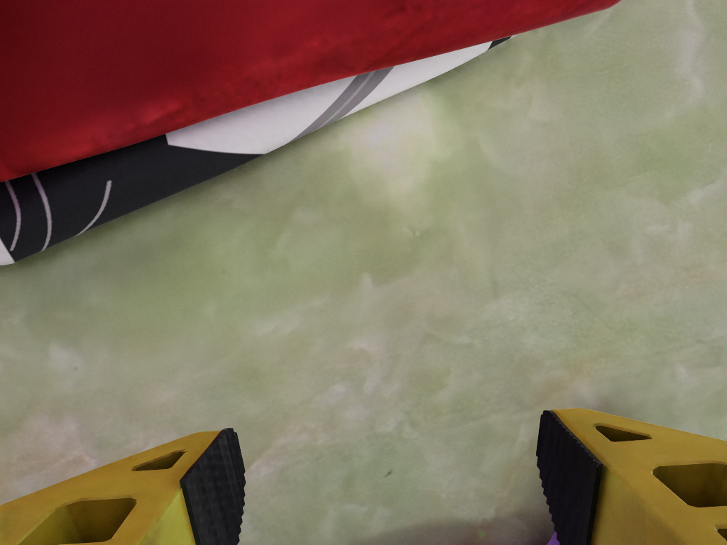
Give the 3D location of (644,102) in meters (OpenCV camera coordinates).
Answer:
(0.109, -0.066, 0.225)

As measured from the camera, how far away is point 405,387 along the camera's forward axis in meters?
0.215

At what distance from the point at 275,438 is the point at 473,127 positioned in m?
0.139

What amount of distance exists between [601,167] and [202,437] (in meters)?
0.189

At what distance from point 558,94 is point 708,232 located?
7.8 centimetres

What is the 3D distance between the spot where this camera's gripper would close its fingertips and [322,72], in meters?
0.131

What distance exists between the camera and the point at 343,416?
0.214 meters

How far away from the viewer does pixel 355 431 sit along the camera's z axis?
0.213 m

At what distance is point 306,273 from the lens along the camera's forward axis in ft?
0.713

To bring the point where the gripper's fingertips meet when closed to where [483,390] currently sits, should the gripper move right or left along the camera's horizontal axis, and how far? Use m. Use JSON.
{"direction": "right", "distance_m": 0.040}

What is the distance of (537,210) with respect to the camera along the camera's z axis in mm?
221

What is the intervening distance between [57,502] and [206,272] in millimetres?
150

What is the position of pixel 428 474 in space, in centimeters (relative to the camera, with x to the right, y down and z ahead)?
(2.4, 7.4, 21.3)

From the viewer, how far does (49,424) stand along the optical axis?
212 millimetres

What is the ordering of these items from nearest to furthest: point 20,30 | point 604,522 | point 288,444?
point 604,522 → point 20,30 → point 288,444

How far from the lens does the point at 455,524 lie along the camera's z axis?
212 millimetres

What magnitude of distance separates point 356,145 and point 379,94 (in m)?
0.020

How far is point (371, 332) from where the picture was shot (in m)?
0.216

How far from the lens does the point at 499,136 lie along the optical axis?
22.3 centimetres

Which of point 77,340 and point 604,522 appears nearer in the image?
point 604,522

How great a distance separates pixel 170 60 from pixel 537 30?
0.455ft

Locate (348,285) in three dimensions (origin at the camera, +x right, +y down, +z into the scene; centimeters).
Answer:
(-0.5, 0.5, 21.7)

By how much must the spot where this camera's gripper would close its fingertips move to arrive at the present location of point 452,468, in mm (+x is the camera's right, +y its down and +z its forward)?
(29, 44, 117)

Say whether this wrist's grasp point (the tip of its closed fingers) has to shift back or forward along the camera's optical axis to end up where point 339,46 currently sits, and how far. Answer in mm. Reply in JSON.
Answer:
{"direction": "forward", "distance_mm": 85}

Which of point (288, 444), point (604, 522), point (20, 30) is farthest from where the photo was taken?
point (288, 444)

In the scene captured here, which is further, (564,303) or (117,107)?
(564,303)

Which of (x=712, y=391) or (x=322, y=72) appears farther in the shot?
(x=712, y=391)
